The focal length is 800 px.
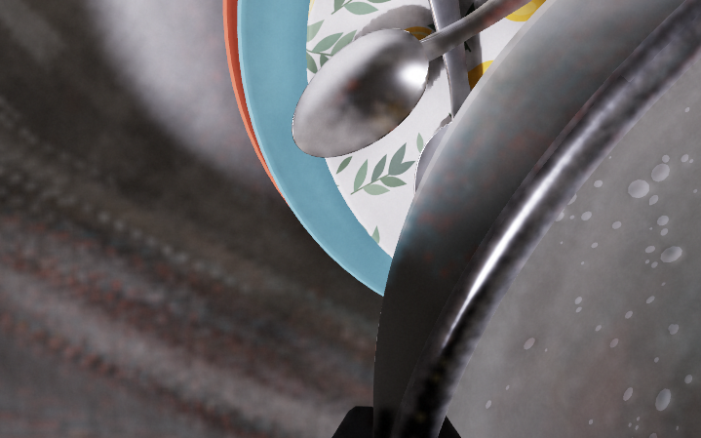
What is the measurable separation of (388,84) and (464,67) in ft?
0.07

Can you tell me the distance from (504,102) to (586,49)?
13mm

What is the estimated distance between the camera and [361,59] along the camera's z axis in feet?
0.74

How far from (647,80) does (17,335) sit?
226 mm

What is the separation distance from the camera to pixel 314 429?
11.83 inches

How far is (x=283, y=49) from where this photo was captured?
0.780 feet

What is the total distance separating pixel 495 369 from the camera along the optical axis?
0.15 m

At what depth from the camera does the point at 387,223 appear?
26.1 centimetres

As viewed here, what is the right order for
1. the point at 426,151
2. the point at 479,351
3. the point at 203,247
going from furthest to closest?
1. the point at 203,247
2. the point at 426,151
3. the point at 479,351

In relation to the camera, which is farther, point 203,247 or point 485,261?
point 203,247

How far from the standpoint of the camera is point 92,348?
0.862ft

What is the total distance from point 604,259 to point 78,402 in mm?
166

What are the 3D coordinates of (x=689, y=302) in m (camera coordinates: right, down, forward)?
(0.071, 0.018, 0.168)

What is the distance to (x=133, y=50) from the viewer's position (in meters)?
0.26

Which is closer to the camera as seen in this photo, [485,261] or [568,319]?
[485,261]

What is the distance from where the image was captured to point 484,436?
0.491 feet

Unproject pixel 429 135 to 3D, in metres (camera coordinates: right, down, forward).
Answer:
(0.025, -0.027, 0.258)
